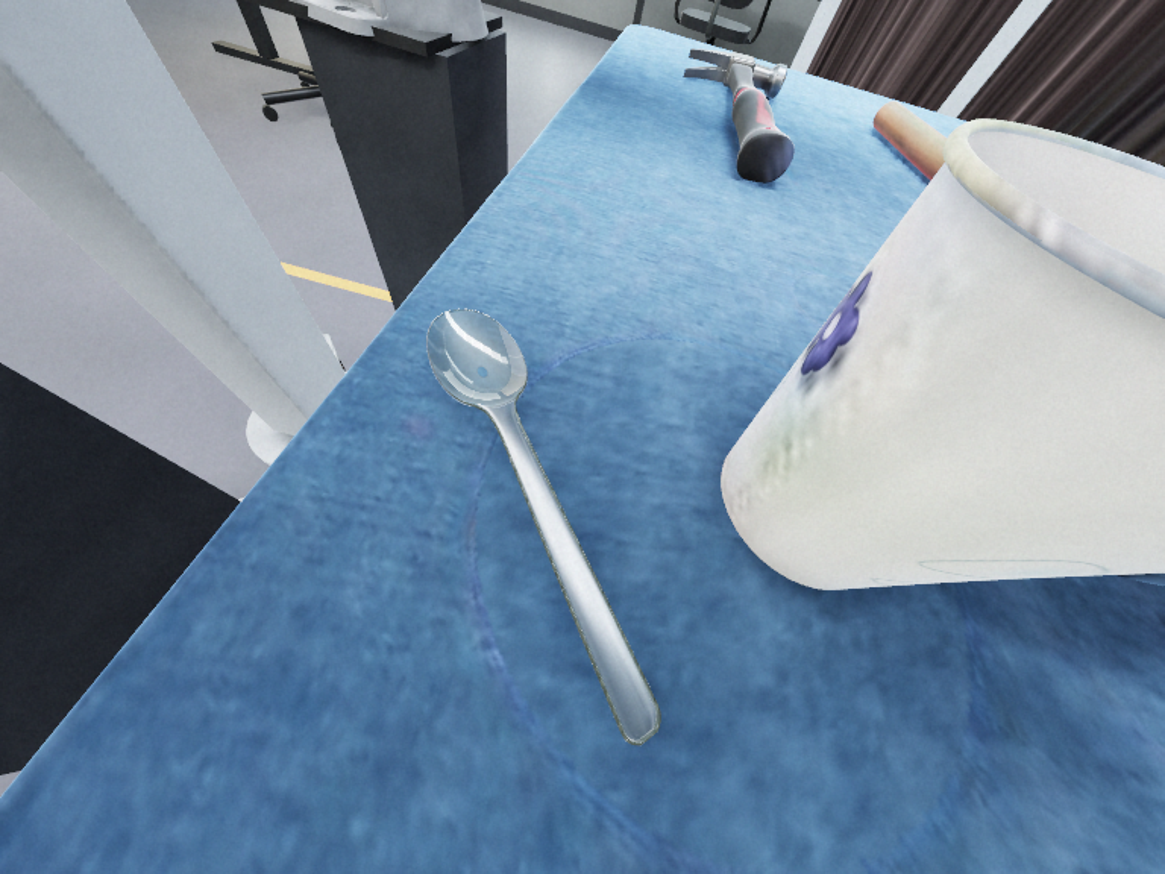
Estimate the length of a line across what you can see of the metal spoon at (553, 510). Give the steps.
Physical size ≈ 13.3 cm
Opposite edges: (450, 311), (661, 716)
Size in the image = √((661 - 450)² + (716 - 311)²) = 457 px
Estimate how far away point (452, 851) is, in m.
0.062
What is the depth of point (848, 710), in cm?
8.4
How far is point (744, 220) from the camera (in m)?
0.221
